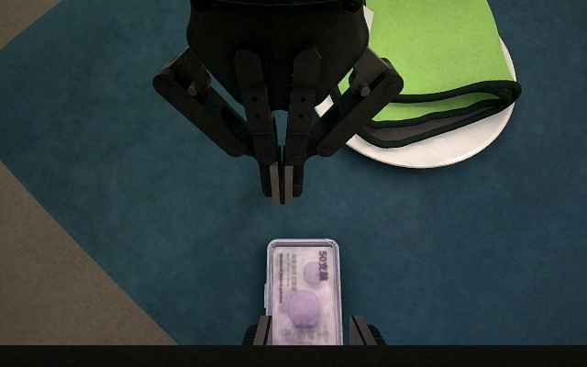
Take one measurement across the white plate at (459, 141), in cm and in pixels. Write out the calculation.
Real size ≈ 12.9 cm
Edge pixels: (366, 156), (503, 129)
Size in pixels = √((503 - 366)² + (156 - 129)²) = 140 px
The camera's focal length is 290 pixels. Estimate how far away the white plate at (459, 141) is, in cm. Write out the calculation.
Depth = focal length · real size / size in pixels = 290 · 12.9 / 140 = 26.7 cm
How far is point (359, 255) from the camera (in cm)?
25.1
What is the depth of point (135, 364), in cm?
2.3
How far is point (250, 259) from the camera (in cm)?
25.0
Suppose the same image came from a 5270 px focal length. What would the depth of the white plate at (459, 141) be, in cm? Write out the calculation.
Depth = focal length · real size / size in pixels = 5270 · 12.9 / 140 = 485.6 cm
